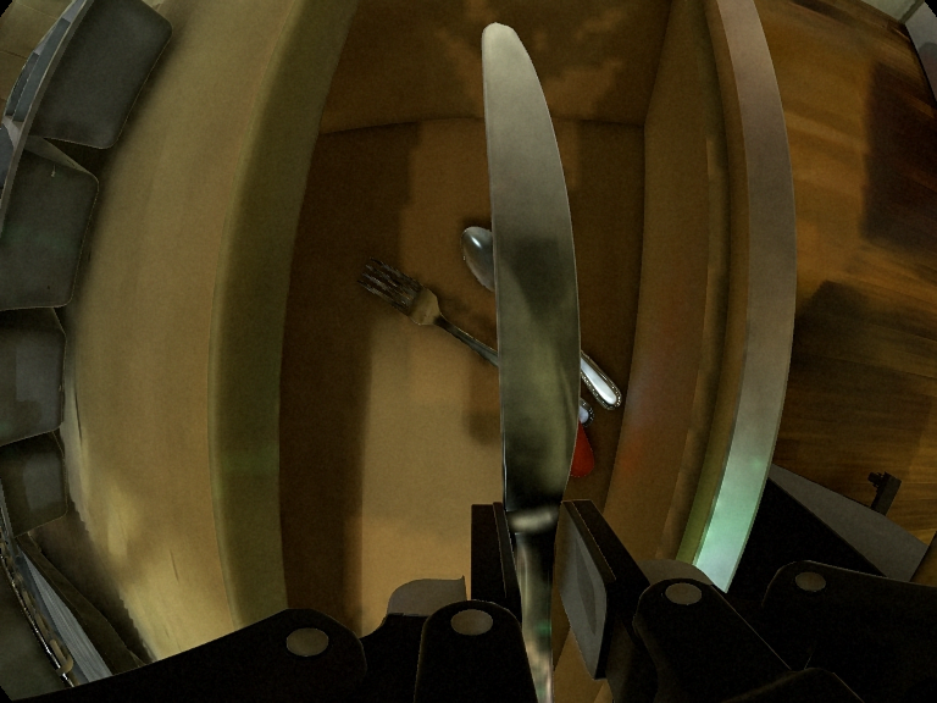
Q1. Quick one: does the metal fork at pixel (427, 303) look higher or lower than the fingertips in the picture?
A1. In the picture, the metal fork at pixel (427, 303) appears higher than the fingertips.

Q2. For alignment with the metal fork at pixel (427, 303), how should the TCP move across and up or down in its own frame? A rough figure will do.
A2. Go 2 inches to the left and 3 inches up.

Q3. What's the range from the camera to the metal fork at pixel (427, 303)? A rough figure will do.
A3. I'd say 12 inches.

